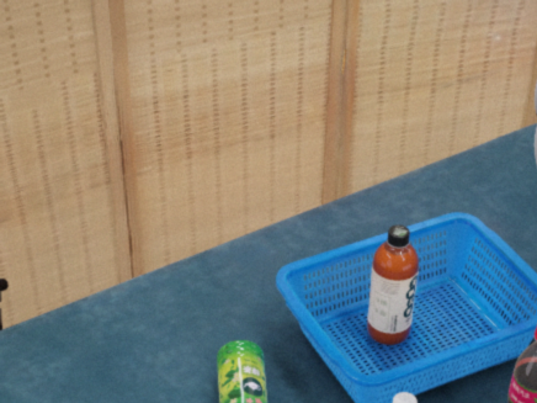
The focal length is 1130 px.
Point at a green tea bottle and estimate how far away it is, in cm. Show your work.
Pixel: (248, 386)
Edges: (219, 398), (267, 395)
Apparent span = √((267 - 219)² + (398 - 395)²) = 48 px
Physical span ≈ 6.5 cm
Depth = focal length · physical span / apparent span = 1130 · 6.5 / 48 = 153.0 cm
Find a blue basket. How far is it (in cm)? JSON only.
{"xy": [351, 378], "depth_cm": 148.3}
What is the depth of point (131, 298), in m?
1.74
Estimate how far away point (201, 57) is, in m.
2.31
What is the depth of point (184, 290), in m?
1.76
